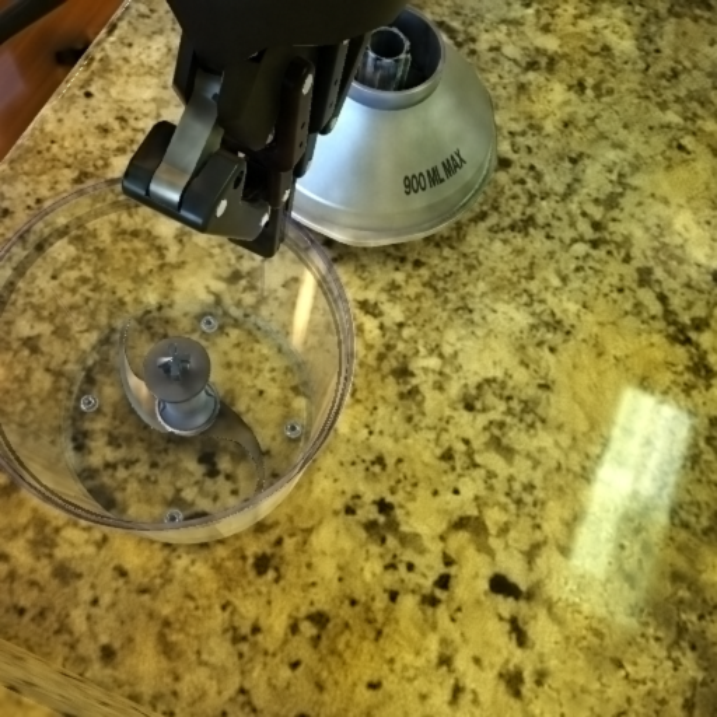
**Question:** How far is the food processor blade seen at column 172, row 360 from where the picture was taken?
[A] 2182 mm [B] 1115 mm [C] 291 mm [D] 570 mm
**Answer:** C

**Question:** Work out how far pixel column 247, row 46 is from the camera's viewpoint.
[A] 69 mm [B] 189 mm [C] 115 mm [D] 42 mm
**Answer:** B

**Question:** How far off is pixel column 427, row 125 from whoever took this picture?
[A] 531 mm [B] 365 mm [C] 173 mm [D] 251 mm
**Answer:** B

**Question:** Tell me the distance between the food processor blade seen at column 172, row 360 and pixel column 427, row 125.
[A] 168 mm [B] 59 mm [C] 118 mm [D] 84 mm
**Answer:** A

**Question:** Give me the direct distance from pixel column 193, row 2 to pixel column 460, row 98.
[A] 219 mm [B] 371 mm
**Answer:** A

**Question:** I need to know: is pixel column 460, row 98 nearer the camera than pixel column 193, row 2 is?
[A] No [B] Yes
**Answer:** A

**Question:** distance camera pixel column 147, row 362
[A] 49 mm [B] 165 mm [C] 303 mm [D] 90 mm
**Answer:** C

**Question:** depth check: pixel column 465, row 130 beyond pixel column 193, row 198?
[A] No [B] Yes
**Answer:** B

